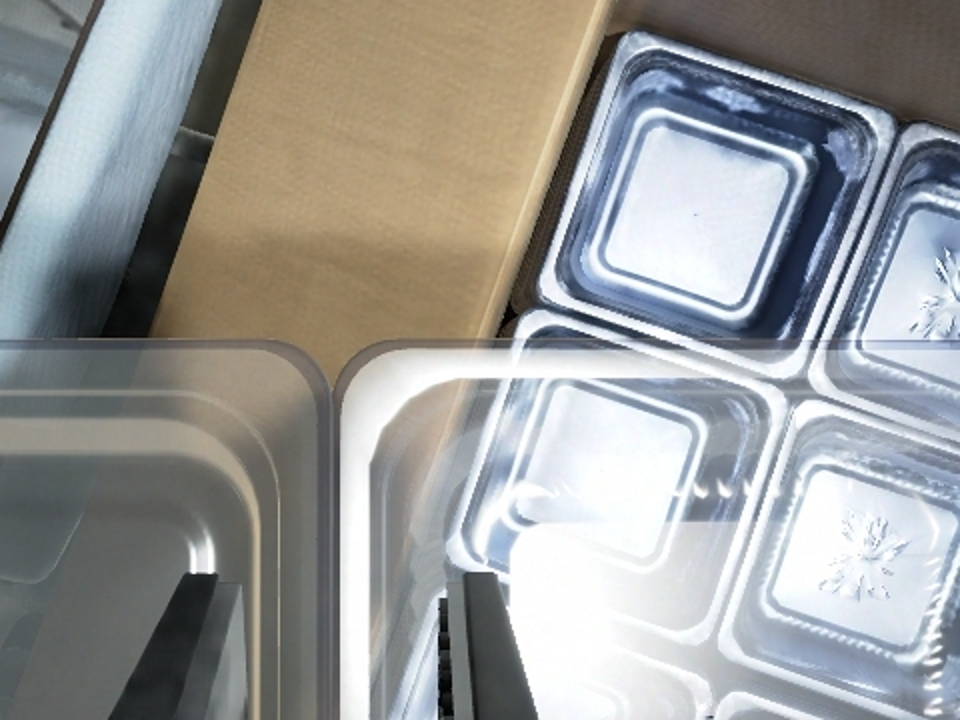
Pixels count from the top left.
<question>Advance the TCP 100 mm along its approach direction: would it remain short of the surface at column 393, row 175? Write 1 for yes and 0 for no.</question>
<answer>1</answer>
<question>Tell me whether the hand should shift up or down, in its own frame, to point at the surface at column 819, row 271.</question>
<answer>down</answer>
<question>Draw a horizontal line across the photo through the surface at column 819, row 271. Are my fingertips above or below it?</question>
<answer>below</answer>
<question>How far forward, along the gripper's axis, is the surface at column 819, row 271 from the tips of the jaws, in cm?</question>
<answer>29.4 cm</answer>
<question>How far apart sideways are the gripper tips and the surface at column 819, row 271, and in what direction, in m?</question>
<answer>right 0.158 m</answer>
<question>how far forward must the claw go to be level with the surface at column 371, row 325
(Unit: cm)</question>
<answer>16.6 cm</answer>
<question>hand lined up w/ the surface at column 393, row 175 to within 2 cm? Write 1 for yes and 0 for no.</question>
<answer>0</answer>
